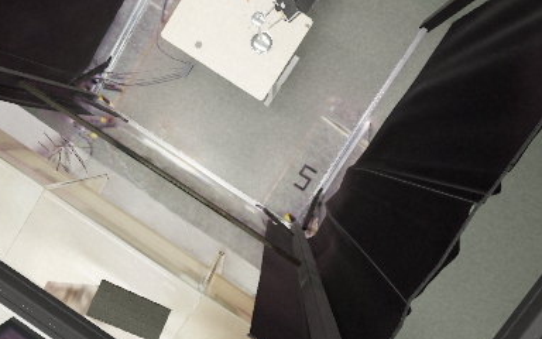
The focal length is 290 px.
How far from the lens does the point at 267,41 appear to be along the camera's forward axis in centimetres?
183.3

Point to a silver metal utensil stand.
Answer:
(263, 40)

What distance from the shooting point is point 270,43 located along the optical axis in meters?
1.839

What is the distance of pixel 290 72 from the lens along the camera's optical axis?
255.8cm

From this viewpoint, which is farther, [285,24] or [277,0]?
[285,24]

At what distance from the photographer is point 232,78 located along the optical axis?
73.68 inches

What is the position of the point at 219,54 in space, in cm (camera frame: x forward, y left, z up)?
(185.6, 33.3, 75.5)

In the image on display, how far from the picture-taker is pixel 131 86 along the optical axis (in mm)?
2592

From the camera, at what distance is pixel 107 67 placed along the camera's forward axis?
2494 millimetres

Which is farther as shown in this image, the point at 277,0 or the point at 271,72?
the point at 271,72

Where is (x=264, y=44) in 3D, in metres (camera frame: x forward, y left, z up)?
(1.832, 0.040, 0.801)

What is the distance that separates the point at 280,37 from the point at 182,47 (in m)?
0.635

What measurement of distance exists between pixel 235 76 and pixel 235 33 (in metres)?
0.278

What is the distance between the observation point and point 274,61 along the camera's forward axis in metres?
1.860

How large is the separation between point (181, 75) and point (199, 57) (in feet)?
2.598

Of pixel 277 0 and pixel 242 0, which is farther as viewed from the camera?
pixel 242 0

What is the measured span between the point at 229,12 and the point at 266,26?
25.4 cm

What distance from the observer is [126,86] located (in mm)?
2587
